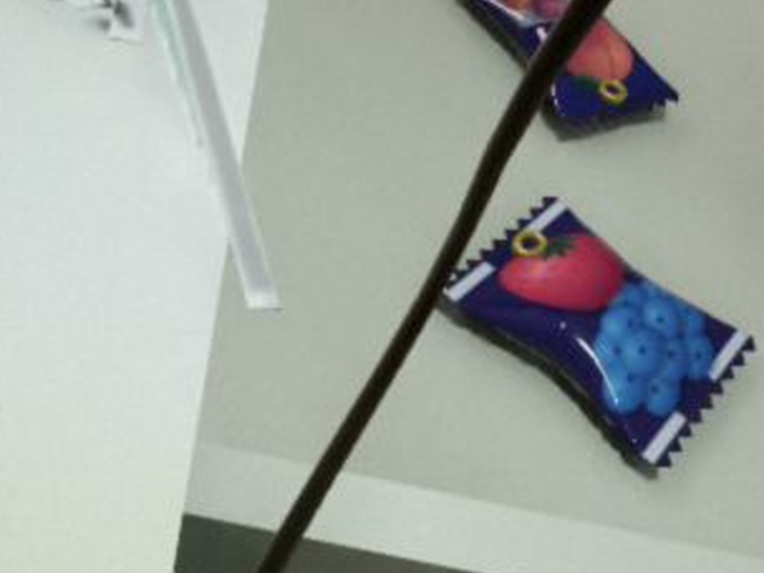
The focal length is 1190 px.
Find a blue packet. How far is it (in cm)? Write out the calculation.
Pixel: (568, 299)
Endpoints: (494, 249), (713, 408)
Size in pixels = √((713 − 494)² + (408 − 249)²) = 271 px
Actual size ≈ 5.4 cm
Depth = focal length × actual size / size in pixels = 1190 × 5.4 / 271 = 23.7 cm
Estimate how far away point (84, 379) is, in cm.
11.6
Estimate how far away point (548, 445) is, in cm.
23.5
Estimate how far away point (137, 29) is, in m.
0.145
